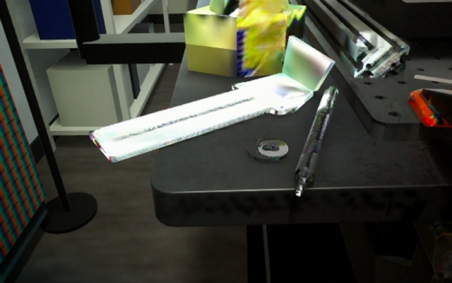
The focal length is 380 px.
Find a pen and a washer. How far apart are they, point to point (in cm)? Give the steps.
Pen: pixel (310, 167), depth: about 19.7 cm
Washer: pixel (256, 148), depth: about 22.9 cm
Offset across the image: about 2.7 cm
Depth offset = 22.9 - 19.7 = 3.2 cm
Straight-line distance = sqrt(offset across the image^2 + depth offset^2) = sqrt(2.7^2 + 3.2^2) = 4.2 cm
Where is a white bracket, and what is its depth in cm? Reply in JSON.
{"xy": [196, 119], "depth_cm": 25.8}
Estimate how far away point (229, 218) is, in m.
0.208
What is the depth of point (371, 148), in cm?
23.0
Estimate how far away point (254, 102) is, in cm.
27.9
